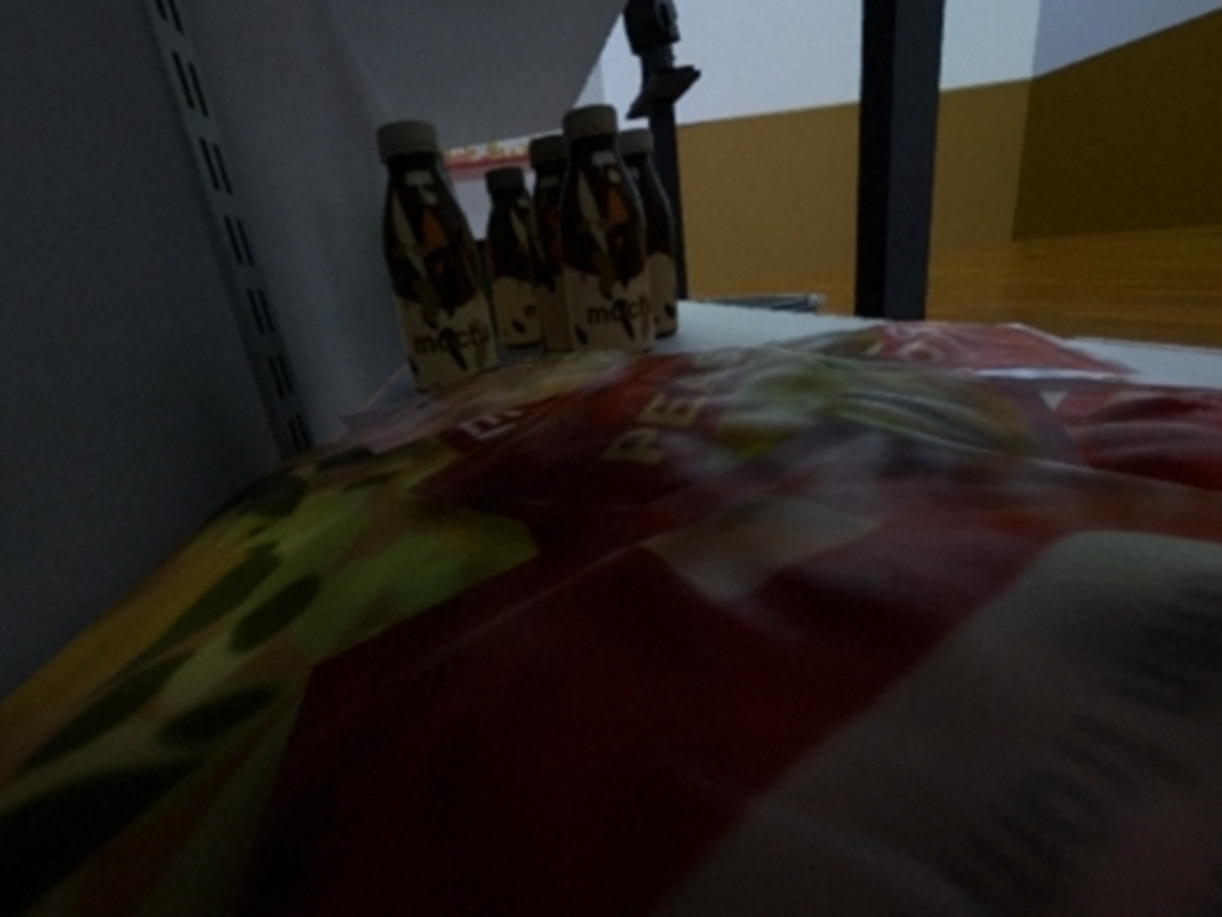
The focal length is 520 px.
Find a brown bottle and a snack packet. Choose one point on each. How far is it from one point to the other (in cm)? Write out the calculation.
Brown bottle: pixel (619, 221), depth ≈ 32.3 cm
Snack packet: pixel (436, 415), depth ≈ 16.3 cm
Difference across the image ≈ 15.0 cm
Depth difference = 32.3 - 16.3 = 16.0 cm
Straight-line distance = sqrt(difference across the image^2 + depth difference^2) = sqrt(15.0^2 + 16.0^2) = 21.9 cm
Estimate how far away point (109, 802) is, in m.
0.061
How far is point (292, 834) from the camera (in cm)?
4.7
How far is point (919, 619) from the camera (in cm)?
3.8
